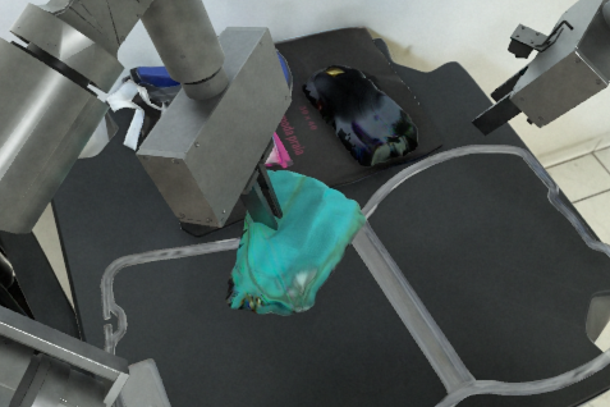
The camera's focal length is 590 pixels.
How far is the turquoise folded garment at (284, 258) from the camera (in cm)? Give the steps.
Real span ≈ 16.5 cm
Opposite edges: (256, 313), (323, 183)
Span in the image = √((323 − 256)² + (313 − 183)²) = 146 px
Distance from the camera = focal length × real span / span in the image = 590 × 16.5 / 146 = 66.7 cm
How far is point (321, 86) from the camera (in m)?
0.922
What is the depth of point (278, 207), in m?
0.614
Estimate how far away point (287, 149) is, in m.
0.877
